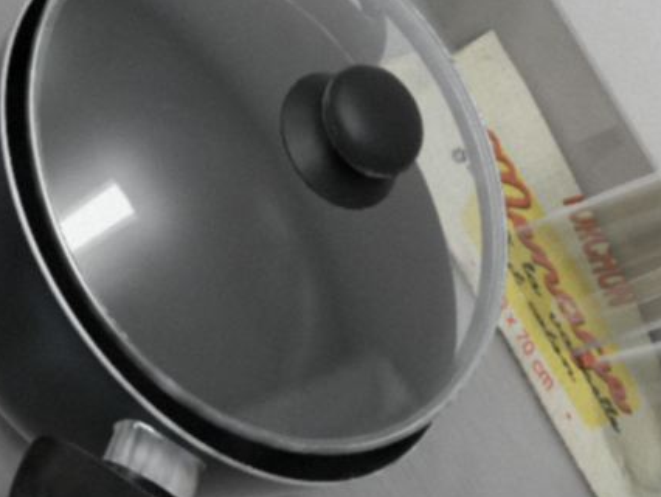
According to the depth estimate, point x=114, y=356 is 32.8 centimeters from the camera.
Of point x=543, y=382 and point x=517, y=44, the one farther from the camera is point x=517, y=44.
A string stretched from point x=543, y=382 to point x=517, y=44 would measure 34.7 centimeters.
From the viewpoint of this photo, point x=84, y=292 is 22.6 centimeters away.
